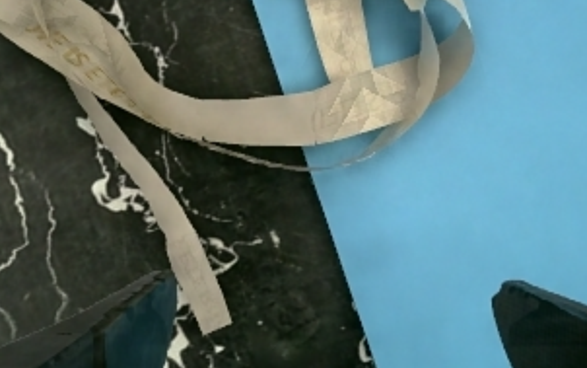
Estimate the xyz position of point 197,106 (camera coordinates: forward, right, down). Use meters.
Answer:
(0.186, -0.038, -0.031)

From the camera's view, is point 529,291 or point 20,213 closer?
point 529,291

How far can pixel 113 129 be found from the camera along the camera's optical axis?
198 millimetres

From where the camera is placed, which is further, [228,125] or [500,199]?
[500,199]

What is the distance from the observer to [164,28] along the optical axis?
205mm

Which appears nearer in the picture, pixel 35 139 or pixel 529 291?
pixel 529 291

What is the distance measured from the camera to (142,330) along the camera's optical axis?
0.106 m

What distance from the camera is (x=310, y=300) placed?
226 mm

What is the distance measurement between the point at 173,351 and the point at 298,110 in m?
0.124

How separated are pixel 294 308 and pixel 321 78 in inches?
4.14

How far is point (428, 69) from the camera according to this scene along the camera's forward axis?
19.7 cm

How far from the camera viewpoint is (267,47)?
21.0 centimetres

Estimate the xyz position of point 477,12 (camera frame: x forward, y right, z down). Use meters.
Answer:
(0.209, 0.080, -0.076)

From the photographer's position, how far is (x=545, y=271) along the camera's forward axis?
22.7 centimetres

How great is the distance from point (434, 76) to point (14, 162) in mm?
181

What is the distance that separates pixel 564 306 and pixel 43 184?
0.199 metres

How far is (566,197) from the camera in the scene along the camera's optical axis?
0.732 ft
